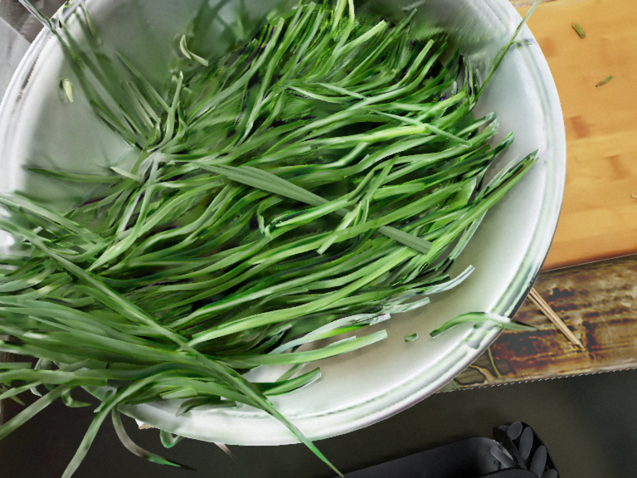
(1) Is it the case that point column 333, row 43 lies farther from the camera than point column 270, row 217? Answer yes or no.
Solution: Yes
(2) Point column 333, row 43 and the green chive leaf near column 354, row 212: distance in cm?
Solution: About 16.8 cm apart.
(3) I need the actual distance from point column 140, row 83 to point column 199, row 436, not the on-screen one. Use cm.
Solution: roughly 30.1 cm
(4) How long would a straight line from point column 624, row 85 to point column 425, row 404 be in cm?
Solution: Straight line: 85.9 cm.
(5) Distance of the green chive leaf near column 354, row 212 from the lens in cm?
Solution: 23.5 cm or so.
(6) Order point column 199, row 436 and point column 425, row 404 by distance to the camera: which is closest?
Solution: Point column 199, row 436, by the look of it.
